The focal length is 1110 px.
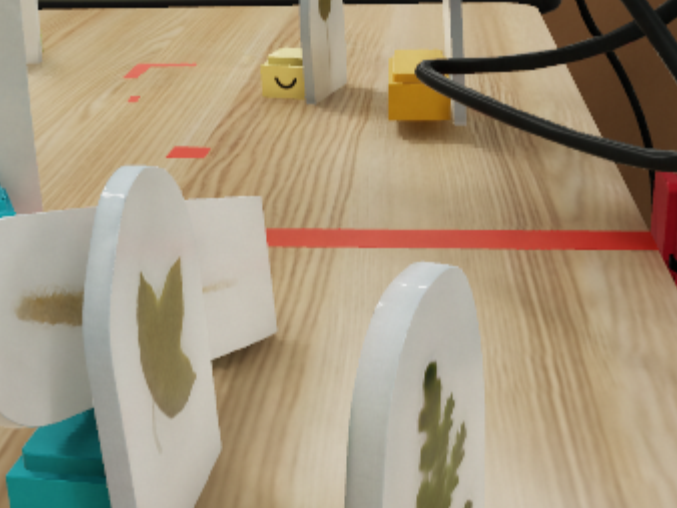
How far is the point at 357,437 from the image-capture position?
162mm

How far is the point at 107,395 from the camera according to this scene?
0.747 feet

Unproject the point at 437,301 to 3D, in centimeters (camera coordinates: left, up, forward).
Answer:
(-1.5, -0.7, 17.3)

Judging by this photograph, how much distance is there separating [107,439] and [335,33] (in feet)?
1.510

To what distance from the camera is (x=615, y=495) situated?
279mm

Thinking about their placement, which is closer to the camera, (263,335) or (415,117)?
(263,335)

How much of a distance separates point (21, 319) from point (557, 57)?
8.55 inches

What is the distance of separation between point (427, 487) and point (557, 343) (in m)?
0.183

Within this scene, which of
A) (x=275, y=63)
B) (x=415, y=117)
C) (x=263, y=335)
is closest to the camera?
(x=263, y=335)

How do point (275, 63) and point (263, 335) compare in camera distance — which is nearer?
point (263, 335)

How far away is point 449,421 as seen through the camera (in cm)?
18.9

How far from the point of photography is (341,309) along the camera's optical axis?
383 millimetres

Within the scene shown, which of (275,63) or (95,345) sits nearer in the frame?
(95,345)

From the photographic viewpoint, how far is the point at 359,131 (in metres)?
0.587

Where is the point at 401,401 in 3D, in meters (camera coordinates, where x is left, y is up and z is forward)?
(-0.009, -0.022, 0.164)

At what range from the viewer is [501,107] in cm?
35.5

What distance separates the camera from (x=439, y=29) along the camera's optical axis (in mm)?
838

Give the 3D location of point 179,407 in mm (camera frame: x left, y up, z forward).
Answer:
(38, -37, 266)

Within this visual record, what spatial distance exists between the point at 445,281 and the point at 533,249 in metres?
0.260

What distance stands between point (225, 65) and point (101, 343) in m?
0.539

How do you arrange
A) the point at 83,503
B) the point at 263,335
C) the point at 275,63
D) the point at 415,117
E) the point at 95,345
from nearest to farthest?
1. the point at 95,345
2. the point at 83,503
3. the point at 263,335
4. the point at 415,117
5. the point at 275,63

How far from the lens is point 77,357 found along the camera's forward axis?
262 millimetres

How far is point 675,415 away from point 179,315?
5.66 inches
